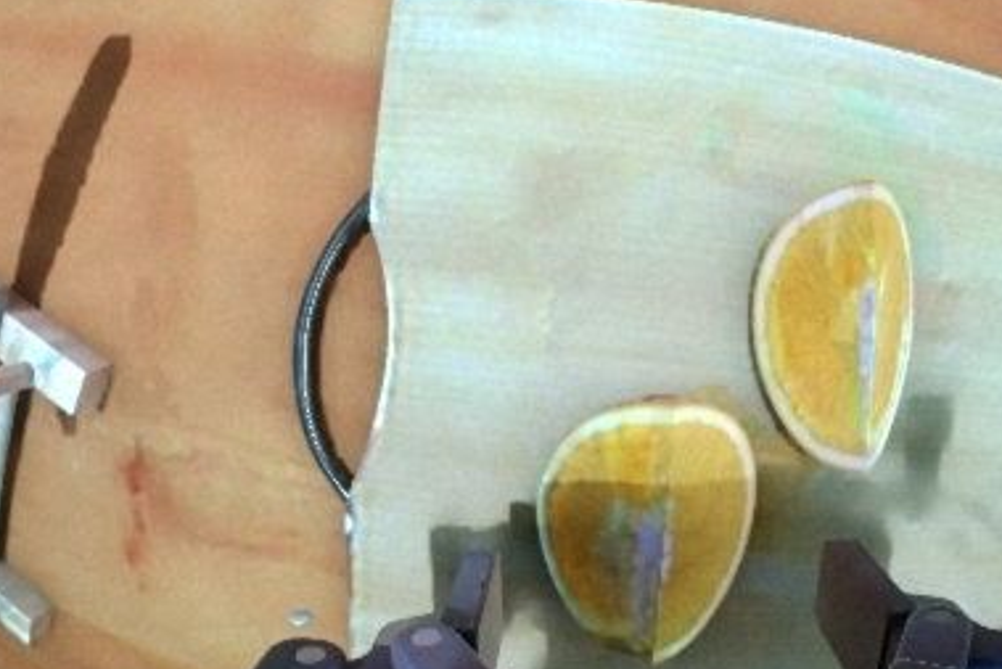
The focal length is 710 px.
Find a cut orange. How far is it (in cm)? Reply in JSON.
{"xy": [680, 535], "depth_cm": 17.6}
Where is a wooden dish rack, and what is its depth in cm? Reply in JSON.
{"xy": [43, 345], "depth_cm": 20.2}
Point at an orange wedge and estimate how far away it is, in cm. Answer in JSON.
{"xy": [844, 376], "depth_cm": 17.4}
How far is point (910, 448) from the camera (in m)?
0.21
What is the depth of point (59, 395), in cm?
20.5
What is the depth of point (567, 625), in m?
0.22
